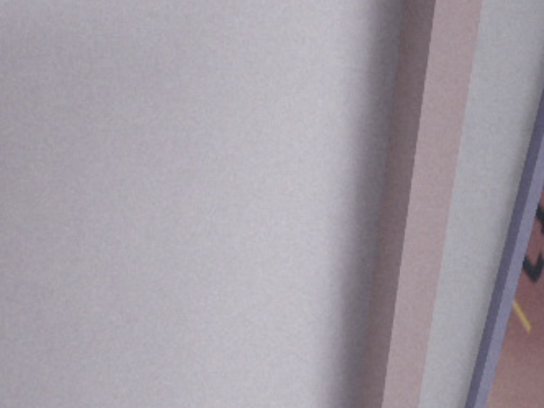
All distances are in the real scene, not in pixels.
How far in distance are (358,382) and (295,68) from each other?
0.064 feet

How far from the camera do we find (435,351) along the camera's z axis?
0.16 meters

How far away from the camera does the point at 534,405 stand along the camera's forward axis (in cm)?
19.2

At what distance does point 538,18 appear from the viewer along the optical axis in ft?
0.45

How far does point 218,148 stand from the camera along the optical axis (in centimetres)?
4.2

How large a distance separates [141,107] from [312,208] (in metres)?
0.01

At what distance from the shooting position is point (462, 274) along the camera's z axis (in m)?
0.15

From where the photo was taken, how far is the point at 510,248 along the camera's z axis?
14.9 centimetres

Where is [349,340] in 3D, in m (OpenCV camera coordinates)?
(0.004, 0.008, 0.048)

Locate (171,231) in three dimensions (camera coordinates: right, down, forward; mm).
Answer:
(-5, 1, 44)

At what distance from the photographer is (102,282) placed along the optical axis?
4.4 cm

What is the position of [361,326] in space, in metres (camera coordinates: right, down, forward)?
(0.005, 0.007, 0.048)

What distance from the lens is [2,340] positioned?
1.76 inches

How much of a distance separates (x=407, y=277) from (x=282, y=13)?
0.01 metres

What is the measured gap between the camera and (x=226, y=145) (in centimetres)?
4.2
